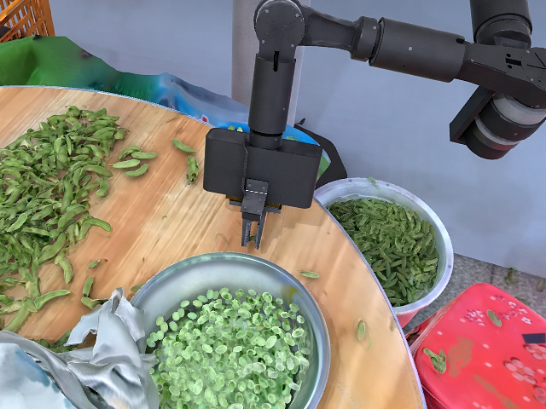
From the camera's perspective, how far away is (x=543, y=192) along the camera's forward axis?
1890mm

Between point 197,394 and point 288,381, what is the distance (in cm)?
10.8

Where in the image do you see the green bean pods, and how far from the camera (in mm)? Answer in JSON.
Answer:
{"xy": [443, 364], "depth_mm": 1031}

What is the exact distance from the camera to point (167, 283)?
703 millimetres

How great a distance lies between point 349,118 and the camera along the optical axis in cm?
203.7

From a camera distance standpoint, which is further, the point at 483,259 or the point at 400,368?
the point at 483,259

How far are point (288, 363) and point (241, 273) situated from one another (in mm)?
130

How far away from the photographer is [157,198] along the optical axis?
34.00 inches

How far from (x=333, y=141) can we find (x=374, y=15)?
0.766 meters

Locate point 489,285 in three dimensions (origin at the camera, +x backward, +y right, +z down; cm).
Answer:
(-114.3, 43.6, 16.2)

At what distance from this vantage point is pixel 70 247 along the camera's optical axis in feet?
2.614

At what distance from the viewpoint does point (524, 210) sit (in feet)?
6.037

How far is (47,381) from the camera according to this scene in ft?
1.787

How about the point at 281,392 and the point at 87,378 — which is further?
the point at 281,392

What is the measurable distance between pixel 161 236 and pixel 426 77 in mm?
425

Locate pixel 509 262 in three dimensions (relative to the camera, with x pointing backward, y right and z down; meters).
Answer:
(-1.718, 0.717, 0.174)

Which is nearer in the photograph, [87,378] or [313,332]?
[87,378]

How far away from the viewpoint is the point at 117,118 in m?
0.949

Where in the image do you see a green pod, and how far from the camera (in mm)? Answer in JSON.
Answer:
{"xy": [194, 169], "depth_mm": 888}
